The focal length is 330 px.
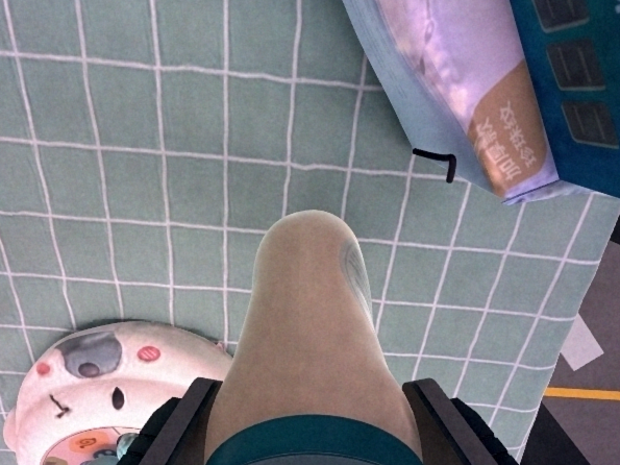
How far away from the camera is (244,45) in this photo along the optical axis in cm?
18.3

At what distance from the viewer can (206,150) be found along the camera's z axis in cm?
20.4

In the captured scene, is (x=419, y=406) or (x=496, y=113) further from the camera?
(x=496, y=113)

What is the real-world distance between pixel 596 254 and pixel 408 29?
225 mm

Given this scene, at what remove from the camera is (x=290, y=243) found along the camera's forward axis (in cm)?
11.8

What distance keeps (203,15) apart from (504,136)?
6.36 inches

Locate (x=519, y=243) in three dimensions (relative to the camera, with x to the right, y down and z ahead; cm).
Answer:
(14.3, 0.7, 23.1)

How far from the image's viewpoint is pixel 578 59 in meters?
0.083

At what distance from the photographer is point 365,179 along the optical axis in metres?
0.213

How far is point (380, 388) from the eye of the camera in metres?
0.070

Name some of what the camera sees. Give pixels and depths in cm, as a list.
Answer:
- beige sauce bottle (300, 309): 8.6 cm

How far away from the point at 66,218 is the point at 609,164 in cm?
27.3

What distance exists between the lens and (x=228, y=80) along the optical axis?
0.190 meters

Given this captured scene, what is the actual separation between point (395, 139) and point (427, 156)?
0.080 meters

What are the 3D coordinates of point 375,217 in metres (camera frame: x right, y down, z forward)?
(0.043, -0.010, 0.223)

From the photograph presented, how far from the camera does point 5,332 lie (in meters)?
0.253

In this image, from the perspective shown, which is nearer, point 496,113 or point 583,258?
point 496,113

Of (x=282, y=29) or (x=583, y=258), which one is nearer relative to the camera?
(x=282, y=29)
